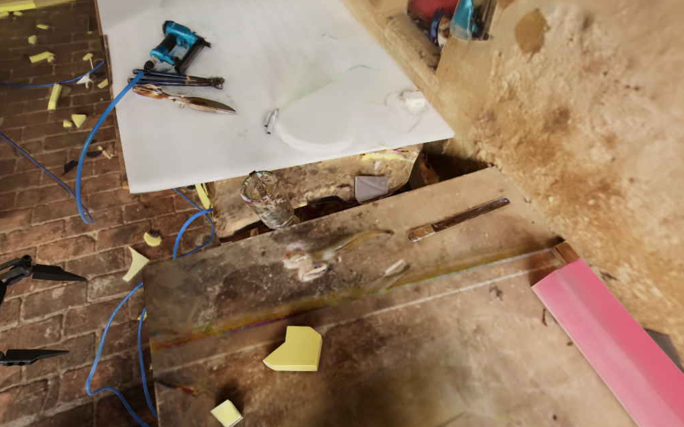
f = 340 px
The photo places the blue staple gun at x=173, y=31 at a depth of 102.1 cm.
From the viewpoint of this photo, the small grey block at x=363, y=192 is 83.8 cm away.
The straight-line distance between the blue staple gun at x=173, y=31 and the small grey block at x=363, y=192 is 77.6 cm.
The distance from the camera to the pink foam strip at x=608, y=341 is 59.1 cm.
